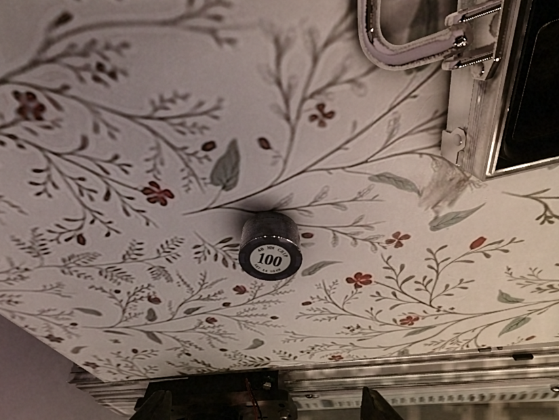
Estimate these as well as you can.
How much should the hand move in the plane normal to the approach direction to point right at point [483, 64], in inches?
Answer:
Go 3.0in right and 4.4in up.
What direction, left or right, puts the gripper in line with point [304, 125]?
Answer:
Should be right.
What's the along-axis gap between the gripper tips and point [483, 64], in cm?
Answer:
3.7cm more.
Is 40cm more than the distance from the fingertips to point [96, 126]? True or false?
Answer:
true
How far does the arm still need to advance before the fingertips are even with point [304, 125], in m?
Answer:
0.074m in the pointing direction.
